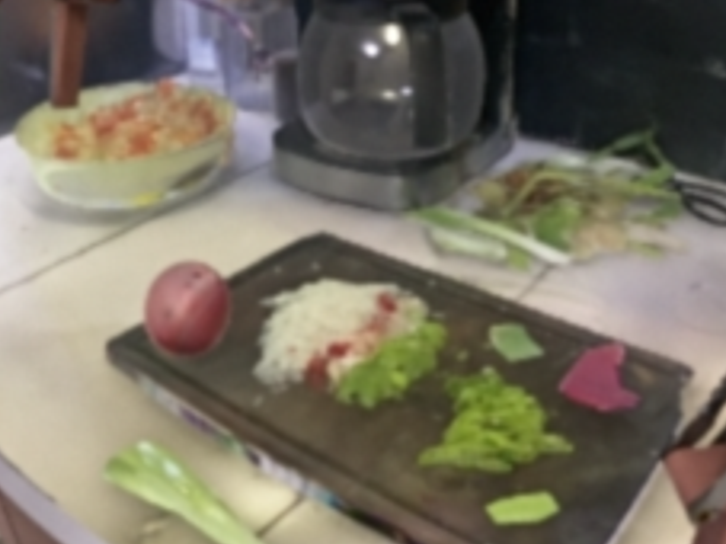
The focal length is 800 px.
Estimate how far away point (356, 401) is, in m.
0.438
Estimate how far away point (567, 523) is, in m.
0.344
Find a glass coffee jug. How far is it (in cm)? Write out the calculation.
Position in the image: (398, 110)
Edges: (298, 73), (485, 73)
Size in pixels = 485 - 298 = 187 px
Real size ≈ 16.5 cm
Depth = focal length * real size / size in pixels = 800 * 16.5 / 187 = 70.6 cm
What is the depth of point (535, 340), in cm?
48.1
